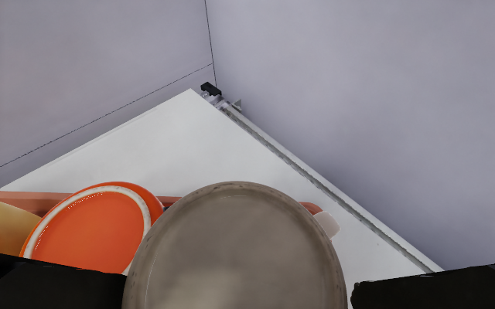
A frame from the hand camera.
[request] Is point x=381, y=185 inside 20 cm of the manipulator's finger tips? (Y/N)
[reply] N
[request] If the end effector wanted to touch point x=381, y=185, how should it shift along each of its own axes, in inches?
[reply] Right by 6.8 in; down by 0.4 in; forward by 7.4 in
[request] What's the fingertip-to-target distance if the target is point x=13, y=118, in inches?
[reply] About 13.4 in
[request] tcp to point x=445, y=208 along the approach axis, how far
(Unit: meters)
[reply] About 0.143 m
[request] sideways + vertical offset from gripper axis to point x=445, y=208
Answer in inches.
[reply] Right by 8.5 in; down by 0.9 in
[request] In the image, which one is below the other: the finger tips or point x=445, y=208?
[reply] The finger tips
